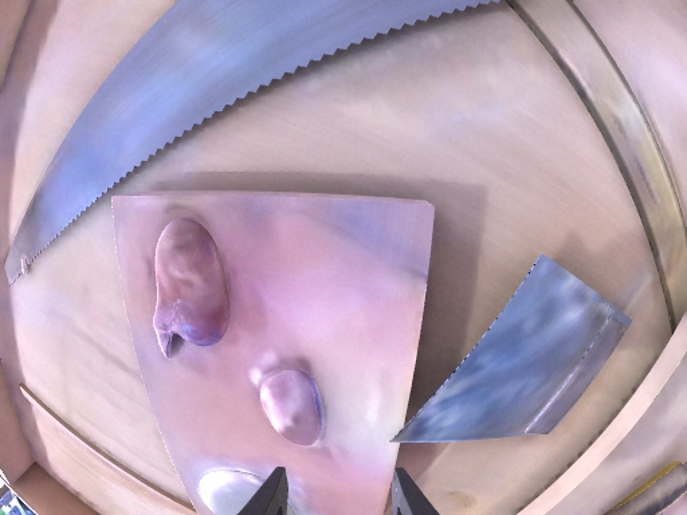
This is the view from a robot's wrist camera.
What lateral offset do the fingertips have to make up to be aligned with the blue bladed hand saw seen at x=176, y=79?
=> left by 81 millimeters
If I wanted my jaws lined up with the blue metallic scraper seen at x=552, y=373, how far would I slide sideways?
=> right by 114 millimeters
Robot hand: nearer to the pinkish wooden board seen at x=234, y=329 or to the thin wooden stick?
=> the pinkish wooden board
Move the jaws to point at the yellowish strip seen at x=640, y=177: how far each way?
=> right by 161 millimeters / up by 116 millimeters
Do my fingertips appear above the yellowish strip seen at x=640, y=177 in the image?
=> no
